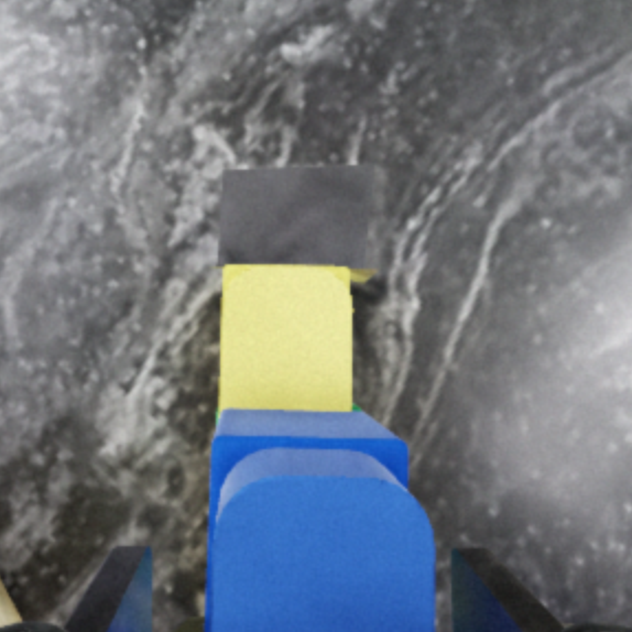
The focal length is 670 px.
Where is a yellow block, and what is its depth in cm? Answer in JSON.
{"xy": [276, 362], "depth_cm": 14.4}
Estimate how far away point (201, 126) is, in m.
0.210
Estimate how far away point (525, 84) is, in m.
0.210
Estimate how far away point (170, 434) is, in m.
0.200
